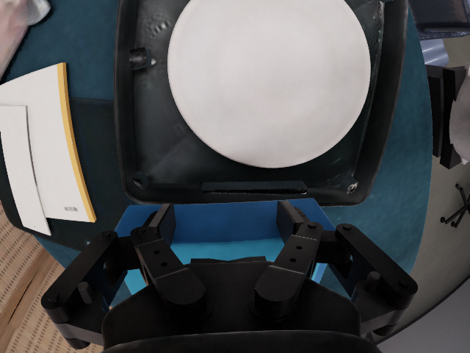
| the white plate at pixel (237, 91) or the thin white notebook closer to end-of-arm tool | the white plate |
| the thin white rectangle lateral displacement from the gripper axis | left 287 mm |
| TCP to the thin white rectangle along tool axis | 79 mm |
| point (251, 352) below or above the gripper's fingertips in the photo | below |
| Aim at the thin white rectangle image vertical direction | up |
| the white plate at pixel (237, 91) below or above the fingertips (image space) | above |
